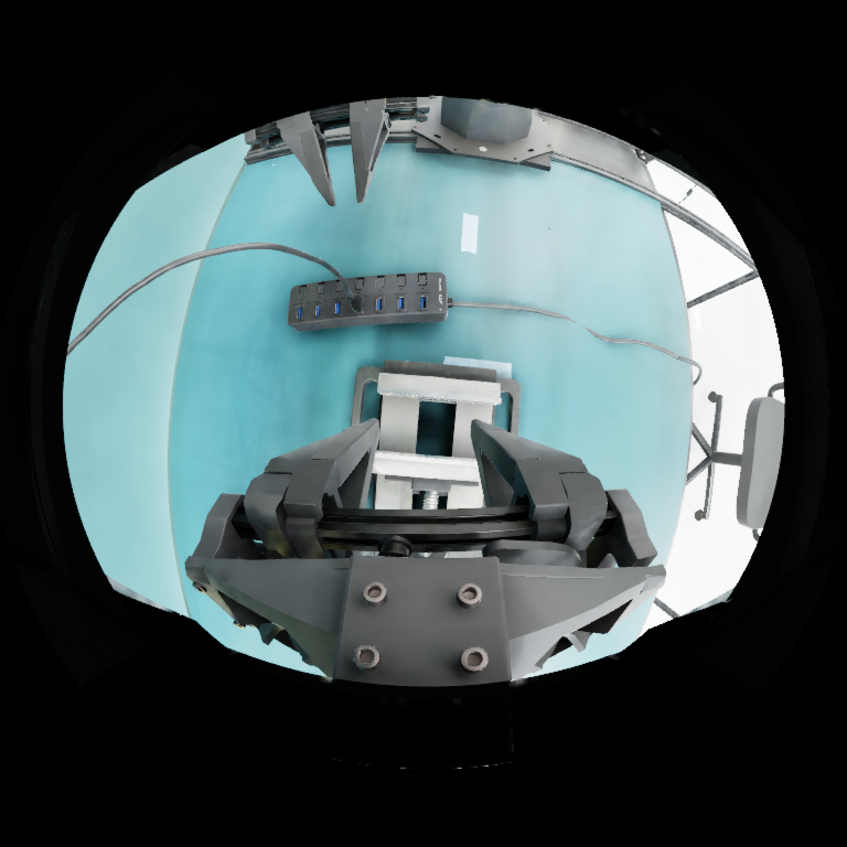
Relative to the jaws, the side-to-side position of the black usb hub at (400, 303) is 0.025 meters left.
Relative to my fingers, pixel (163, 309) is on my left.
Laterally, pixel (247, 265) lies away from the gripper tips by 0.230 meters left.
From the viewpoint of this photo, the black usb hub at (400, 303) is 0.269 meters away.
